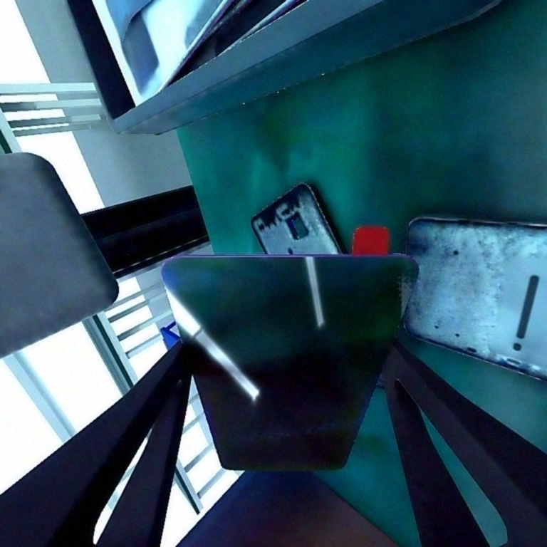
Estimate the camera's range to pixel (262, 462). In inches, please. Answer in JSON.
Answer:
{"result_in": 6.7}
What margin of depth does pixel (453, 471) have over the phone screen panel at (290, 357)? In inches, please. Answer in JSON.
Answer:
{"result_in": 4.0}
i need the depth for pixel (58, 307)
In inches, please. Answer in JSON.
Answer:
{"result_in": 10.2}
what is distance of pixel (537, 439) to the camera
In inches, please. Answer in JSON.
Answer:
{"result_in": 6.2}
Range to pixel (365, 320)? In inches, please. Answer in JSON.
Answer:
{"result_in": 3.8}
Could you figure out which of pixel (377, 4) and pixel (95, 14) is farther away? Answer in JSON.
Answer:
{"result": "pixel (95, 14)"}
